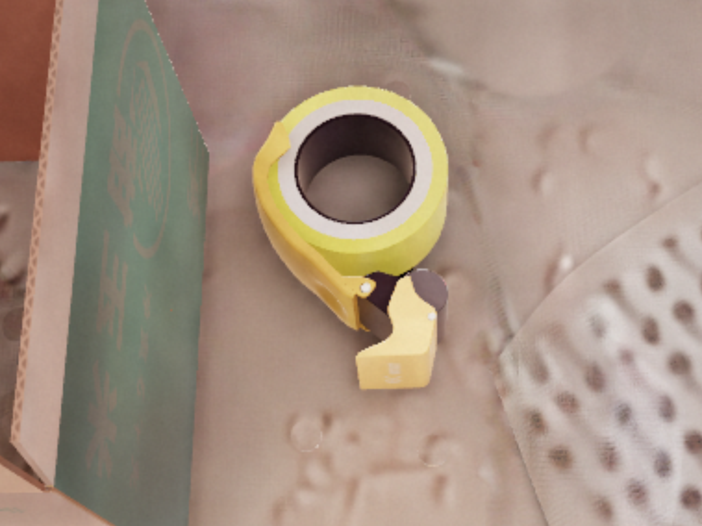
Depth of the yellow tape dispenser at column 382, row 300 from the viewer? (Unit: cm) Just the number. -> 73.6
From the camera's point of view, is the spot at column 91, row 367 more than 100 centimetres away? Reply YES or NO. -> NO
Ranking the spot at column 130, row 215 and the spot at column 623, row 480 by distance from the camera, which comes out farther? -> spot at column 623, row 480
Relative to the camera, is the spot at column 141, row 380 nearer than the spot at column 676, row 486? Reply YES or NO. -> YES
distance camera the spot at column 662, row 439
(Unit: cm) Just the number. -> 75.7
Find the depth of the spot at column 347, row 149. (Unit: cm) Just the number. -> 82.2
